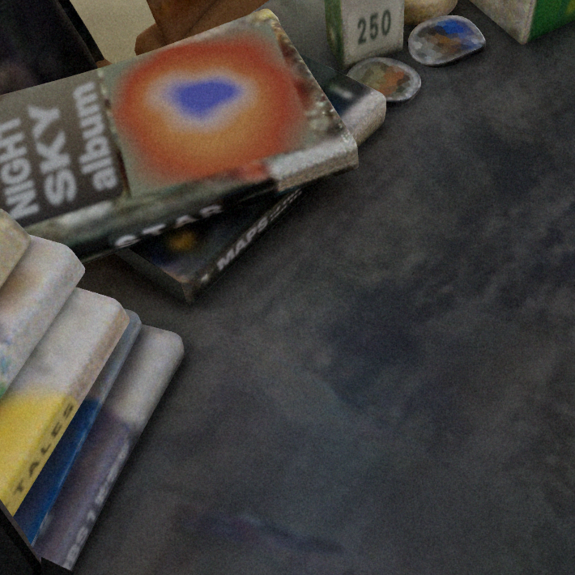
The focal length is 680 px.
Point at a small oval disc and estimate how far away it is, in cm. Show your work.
Pixel: (440, 41)
Edge pixels: (410, 54), (477, 27)
Size in pixels = √((477 − 410)² + (54 − 27)²) = 72 px
Actual size ≈ 6.3 cm
Depth = focal length × actual size / size in pixels = 680 × 6.3 / 72 = 59.5 cm
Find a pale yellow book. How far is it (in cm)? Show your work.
Pixel: (60, 387)
Edge pixels: (14, 377), (74, 414)
Size in pixels = √((74 − 14)² + (414 − 377)²) = 70 px
Actual size ≈ 3.5 cm
Depth = focal length × actual size / size in pixels = 680 × 3.5 / 70 = 34.0 cm
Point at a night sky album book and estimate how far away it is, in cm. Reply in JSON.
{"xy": [207, 142], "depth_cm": 45.5}
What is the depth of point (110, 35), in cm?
177.5
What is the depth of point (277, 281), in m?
0.457
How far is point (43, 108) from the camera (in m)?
0.471
